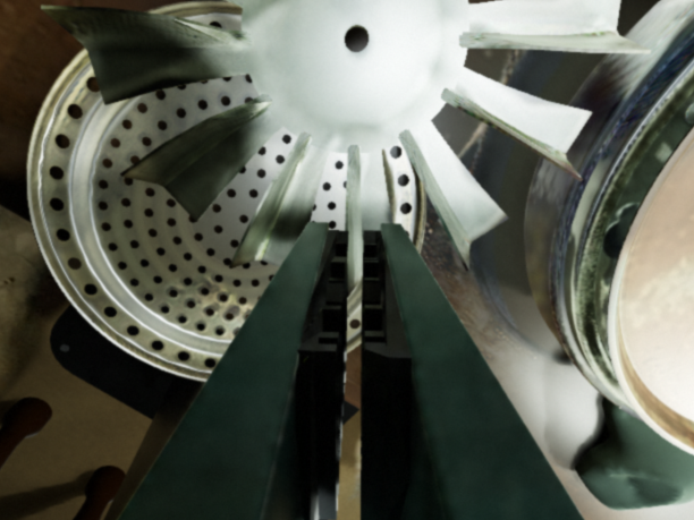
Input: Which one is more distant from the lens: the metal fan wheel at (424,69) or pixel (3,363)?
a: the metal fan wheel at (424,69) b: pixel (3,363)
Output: b
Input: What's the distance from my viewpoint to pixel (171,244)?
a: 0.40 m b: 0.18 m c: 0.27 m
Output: b
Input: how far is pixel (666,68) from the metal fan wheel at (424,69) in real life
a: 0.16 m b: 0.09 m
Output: b
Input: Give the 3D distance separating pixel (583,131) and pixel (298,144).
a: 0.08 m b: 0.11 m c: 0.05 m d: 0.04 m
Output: b
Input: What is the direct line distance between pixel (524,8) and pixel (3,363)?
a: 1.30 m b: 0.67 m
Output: a
